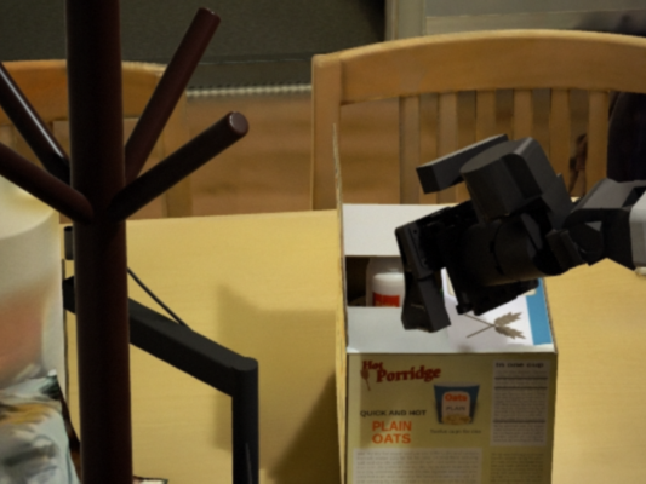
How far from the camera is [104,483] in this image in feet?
6.97

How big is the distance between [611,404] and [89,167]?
4.064 ft

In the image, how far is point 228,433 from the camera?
3.09m

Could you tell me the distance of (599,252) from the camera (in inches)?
103.89

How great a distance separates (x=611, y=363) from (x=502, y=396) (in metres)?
0.36

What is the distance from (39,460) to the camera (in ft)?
9.32

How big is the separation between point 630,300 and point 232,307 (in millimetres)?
433

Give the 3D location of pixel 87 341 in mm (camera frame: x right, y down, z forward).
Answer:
(-159, 68, 2074)

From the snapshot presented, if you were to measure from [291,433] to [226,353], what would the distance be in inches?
23.71

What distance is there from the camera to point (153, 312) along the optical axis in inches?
100.66

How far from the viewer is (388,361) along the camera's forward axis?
2.86m

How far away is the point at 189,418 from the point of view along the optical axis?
311.5cm

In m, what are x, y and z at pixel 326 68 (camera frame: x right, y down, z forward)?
(0.004, -0.206, 3.630)

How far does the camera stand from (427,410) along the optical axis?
2.89 meters

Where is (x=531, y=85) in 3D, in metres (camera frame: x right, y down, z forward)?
(0.251, -0.189, 3.698)

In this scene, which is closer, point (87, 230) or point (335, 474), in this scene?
point (87, 230)

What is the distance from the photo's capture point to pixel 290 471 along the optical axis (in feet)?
9.94

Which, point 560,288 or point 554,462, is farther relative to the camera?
point 560,288

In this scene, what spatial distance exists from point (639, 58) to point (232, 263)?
23.89 inches

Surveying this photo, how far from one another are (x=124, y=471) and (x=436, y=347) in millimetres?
784

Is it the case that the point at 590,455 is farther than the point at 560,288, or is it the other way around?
the point at 560,288

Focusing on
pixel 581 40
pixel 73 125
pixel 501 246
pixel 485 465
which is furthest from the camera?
pixel 581 40

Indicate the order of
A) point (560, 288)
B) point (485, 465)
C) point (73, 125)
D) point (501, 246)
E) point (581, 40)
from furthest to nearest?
point (581, 40), point (560, 288), point (485, 465), point (501, 246), point (73, 125)
